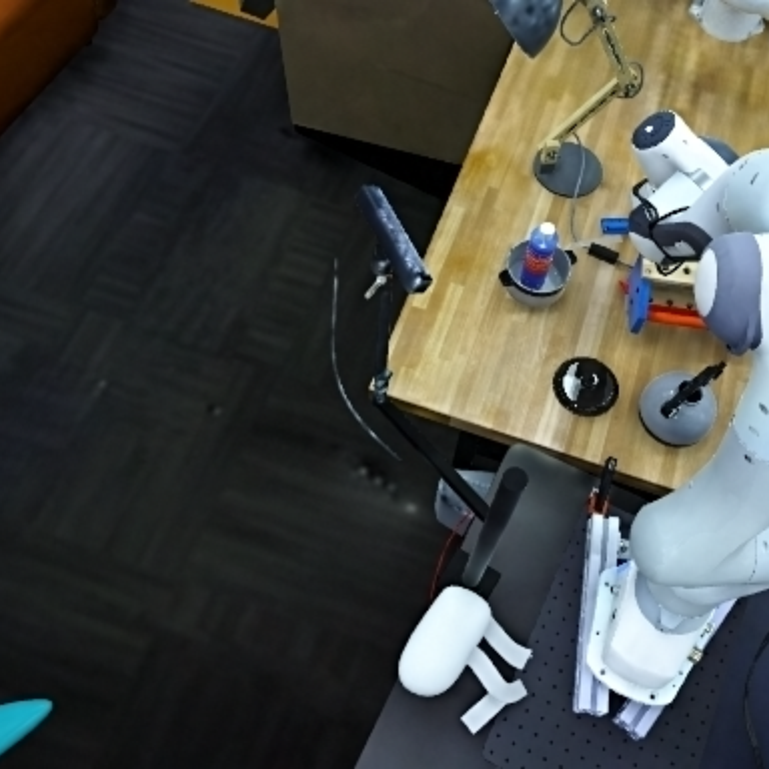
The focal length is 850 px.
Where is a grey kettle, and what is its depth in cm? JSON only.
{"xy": [665, 407], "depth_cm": 142.8}
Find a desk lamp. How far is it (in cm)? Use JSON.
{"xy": [525, 29], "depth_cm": 137.1}
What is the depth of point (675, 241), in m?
1.079
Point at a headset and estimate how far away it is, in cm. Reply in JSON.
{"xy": [423, 653], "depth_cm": 125.0}
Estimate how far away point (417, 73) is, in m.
2.257
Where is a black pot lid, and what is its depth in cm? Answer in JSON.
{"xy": [581, 387], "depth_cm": 154.4}
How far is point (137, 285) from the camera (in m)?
2.431
